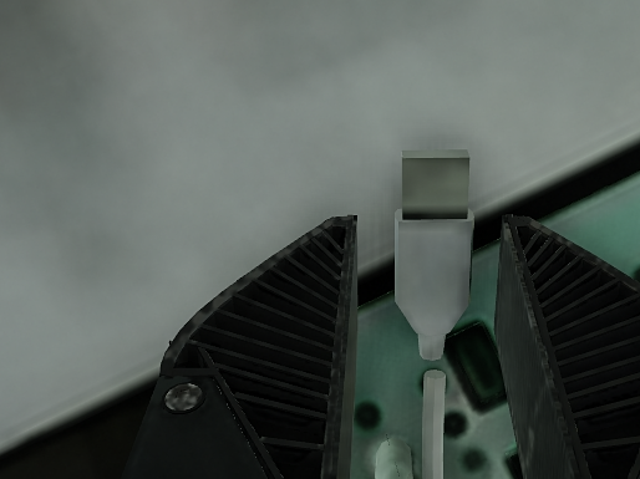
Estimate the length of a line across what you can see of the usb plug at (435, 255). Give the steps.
Physical size ≈ 1.4 cm
Edges: (395, 255), (471, 255)
Size in the image = 471 - 395 = 76 px
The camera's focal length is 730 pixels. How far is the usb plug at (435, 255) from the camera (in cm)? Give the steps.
Distance from the camera = focal length × physical size / size in the image = 730 × 1.4 / 76 = 13.4 cm
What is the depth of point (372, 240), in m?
0.15
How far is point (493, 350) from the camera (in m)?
0.16
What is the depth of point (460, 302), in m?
0.14
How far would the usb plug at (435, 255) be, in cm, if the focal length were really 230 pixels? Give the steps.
Distance from the camera = focal length × physical size / size in the image = 230 × 1.4 / 76 = 4.2 cm
